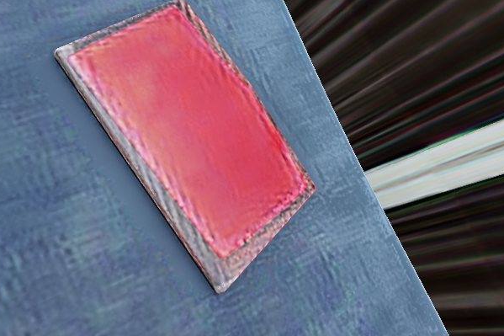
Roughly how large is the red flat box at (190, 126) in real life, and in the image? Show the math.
Real size ≈ 12.2 cm
Endpoints: (119, 22), (269, 241)
Size in pixels = √((269 - 119)² + (241 - 22)²) = 265 px
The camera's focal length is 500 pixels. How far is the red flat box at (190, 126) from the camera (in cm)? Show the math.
Distance = focal length × real size / size in pixels = 500 × 12.2 / 265 = 23.0 cm
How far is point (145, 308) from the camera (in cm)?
20.0
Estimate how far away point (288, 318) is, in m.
0.231
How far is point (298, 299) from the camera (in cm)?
23.8
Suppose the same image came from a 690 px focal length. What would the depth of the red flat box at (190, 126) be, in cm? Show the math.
Distance = focal length × real size / size in pixels = 690 × 12.2 / 265 = 31.8 cm
